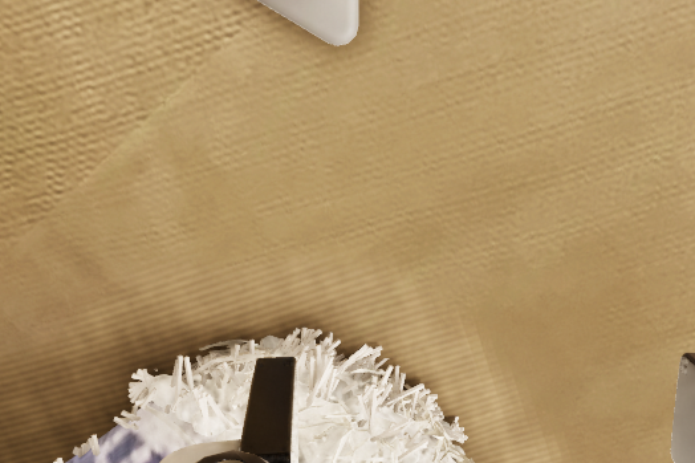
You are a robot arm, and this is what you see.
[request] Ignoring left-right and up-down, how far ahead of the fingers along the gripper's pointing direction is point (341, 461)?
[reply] About 18.6 cm, forward only.
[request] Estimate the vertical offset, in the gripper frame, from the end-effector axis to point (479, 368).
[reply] Go 10.3 cm down.
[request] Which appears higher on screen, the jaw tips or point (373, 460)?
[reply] In the photo, the jaw tips appear higher than point (373, 460).
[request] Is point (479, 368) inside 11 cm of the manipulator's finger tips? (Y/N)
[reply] N
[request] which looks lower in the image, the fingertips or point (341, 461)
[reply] In the image, point (341, 461) appears lower than the fingertips.
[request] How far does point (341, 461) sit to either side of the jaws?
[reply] Should be 2.1 cm left.
